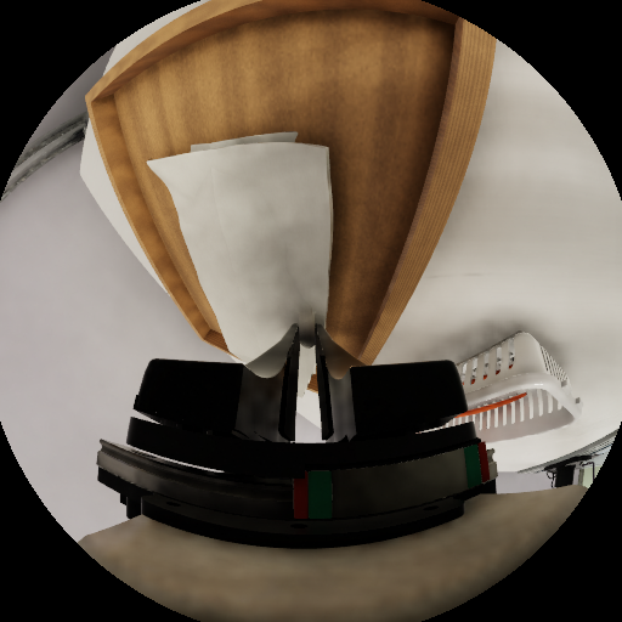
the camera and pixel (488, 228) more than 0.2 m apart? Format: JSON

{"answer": false}

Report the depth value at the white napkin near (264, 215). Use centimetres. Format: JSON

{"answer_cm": 9.3}

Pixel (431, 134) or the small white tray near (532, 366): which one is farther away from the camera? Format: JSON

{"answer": "small white tray near (532, 366)"}

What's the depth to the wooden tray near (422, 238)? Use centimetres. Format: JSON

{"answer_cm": 6.2}

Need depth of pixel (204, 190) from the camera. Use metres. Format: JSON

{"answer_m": 0.088}

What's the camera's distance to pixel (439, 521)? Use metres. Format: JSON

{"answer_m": 0.018}

